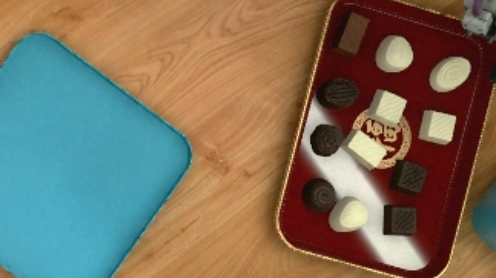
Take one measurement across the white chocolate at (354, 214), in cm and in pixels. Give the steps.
Physical span ≈ 3.3 cm
Edge pixels: (330, 214), (368, 214)
Apparent span = 368 − 330 = 38 px
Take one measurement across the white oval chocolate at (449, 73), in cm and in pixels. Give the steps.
Physical span ≈ 3.9 cm
Edge pixels: (431, 85), (468, 61)
Apparent span = √((468 − 431)² + (85 − 61)²) = 44 px
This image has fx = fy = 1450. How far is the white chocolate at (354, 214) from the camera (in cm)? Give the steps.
Depth = focal length × physical span ÷ apparent span = 1450 × 3.3 ÷ 38 = 125.9 cm
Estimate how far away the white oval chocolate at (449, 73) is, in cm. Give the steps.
Depth = focal length × physical span ÷ apparent span = 1450 × 3.9 ÷ 44 = 128.5 cm
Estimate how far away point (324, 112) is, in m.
1.30
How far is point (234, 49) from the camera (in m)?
1.29
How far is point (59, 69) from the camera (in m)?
1.26
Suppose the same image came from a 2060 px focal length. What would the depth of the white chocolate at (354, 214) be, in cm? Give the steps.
Depth = focal length × physical span ÷ apparent span = 2060 × 3.3 ÷ 38 = 178.9 cm
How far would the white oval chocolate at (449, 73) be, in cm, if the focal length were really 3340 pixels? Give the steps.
Depth = focal length × physical span ÷ apparent span = 3340 × 3.9 ÷ 44 = 296.0 cm
